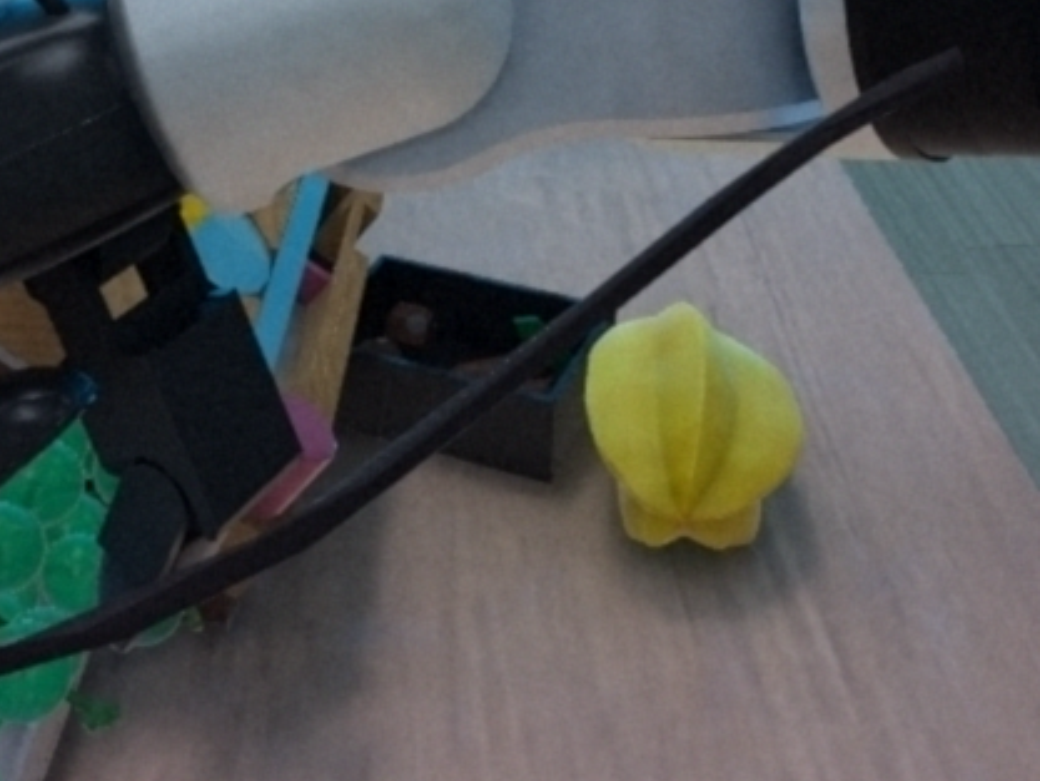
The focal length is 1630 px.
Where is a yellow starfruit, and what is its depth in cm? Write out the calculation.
Location: (647, 405)
Edge pixels: (658, 315), (738, 543)
Apparent size = √((738 − 658)² + (543 − 315)²) = 242 px
Physical size ≈ 7.6 cm
Distance from the camera = focal length × physical size ÷ apparent size = 1630 × 7.6 ÷ 242 = 51.2 cm
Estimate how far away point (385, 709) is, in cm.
43.7
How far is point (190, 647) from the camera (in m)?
0.46
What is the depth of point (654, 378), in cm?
48.7
